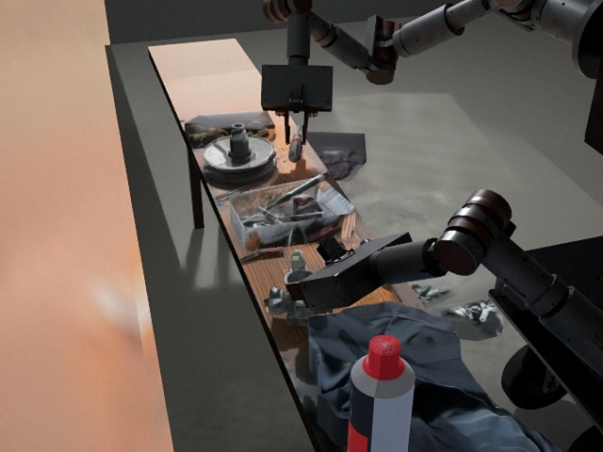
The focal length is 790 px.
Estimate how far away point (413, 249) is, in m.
0.952
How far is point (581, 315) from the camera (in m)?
0.911
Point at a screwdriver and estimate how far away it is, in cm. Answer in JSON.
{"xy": [297, 136], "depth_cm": 163.2}
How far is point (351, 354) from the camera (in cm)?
109.2
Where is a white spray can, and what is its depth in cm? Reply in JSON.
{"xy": [377, 402], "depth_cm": 80.3}
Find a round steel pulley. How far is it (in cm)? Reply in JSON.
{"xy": [251, 151], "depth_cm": 162.2}
